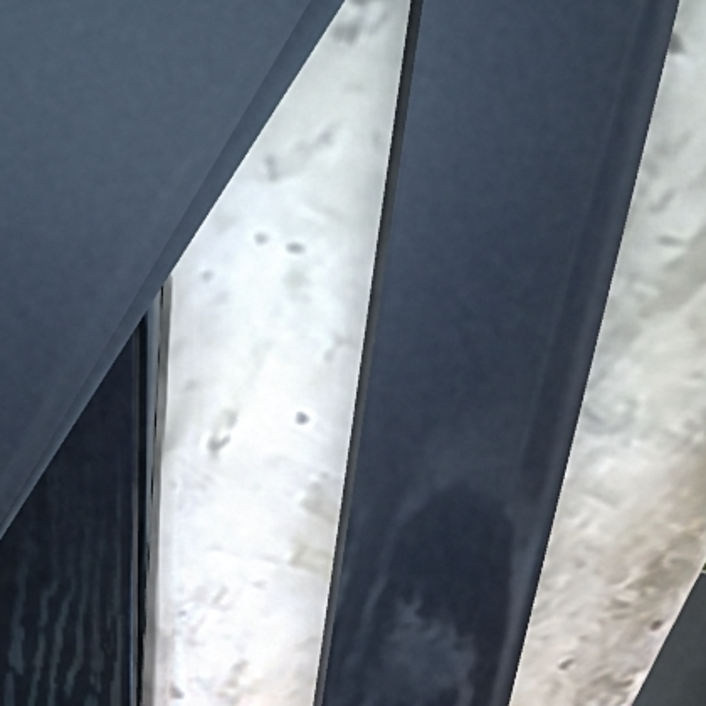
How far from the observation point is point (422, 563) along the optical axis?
31.7cm

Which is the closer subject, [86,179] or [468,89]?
[86,179]

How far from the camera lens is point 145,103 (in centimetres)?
20.0

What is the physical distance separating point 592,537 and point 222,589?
0.309 ft

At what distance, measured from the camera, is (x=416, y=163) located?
260 millimetres

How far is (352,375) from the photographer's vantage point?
30.5 cm

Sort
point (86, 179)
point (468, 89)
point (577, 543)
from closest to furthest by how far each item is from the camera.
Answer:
point (86, 179), point (468, 89), point (577, 543)

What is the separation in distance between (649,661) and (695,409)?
0.083 meters

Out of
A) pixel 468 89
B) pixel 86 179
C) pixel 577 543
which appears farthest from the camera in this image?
pixel 577 543

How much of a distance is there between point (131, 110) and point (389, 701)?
0.195 m

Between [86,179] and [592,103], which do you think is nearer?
[86,179]

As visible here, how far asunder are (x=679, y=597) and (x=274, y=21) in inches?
8.45

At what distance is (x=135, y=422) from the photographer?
10.84 inches

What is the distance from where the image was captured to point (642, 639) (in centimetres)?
35.7

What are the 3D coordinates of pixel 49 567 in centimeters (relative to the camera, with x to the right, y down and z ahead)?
(-6.7, 4.8, 29.0)

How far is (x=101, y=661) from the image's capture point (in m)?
0.307

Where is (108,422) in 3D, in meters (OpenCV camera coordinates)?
(-0.051, 0.014, 0.270)

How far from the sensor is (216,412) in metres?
0.309

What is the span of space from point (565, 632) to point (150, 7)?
0.221m

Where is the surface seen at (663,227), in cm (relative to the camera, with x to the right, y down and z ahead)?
(6.7, -2.7, 28.9)

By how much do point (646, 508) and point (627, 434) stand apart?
24 millimetres

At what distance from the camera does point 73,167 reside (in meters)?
0.205
